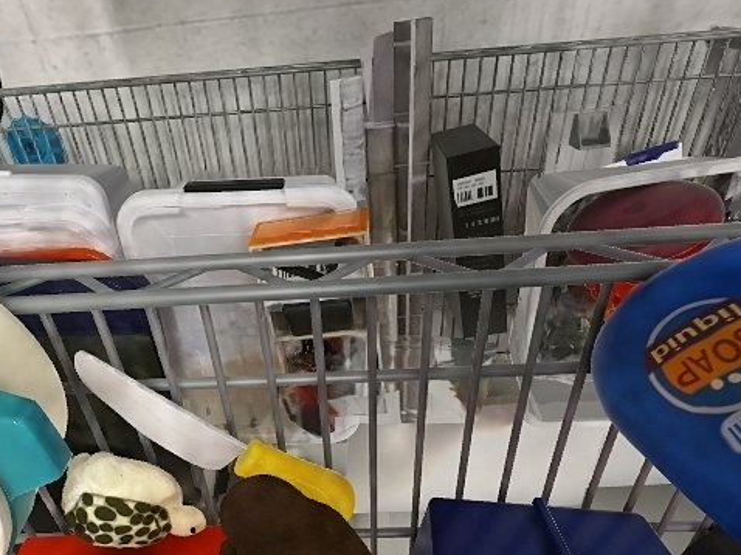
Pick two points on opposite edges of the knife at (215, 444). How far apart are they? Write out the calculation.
Actual size ≈ 12.3 cm
Endpoints: (82, 380), (353, 510)
Size in pixels = √((353 - 82)² + (510 - 380)²) = 301 px
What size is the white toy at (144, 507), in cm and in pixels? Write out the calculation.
Actual size ≈ 6.0 cm
Endpoints: (63, 490), (206, 520)
Size in pixels = √((206 - 63)² + (520 - 490)²) = 146 px
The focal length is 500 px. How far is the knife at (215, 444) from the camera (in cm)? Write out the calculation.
Distance from the camera = focal length × actual size / size in pixels = 500 × 12.3 / 301 = 20.4 cm
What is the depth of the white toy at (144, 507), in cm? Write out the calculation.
Distance from the camera = focal length × actual size / size in pixels = 500 × 6.0 / 146 = 20.5 cm
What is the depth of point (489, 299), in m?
0.174
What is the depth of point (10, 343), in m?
0.168
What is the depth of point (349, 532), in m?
0.122
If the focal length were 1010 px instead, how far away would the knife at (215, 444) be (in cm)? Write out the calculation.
Distance from the camera = focal length × actual size / size in pixels = 1010 × 12.3 / 301 = 41.3 cm
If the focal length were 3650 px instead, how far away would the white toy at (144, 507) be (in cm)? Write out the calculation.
Distance from the camera = focal length × actual size / size in pixels = 3650 × 6.0 / 146 = 150.0 cm
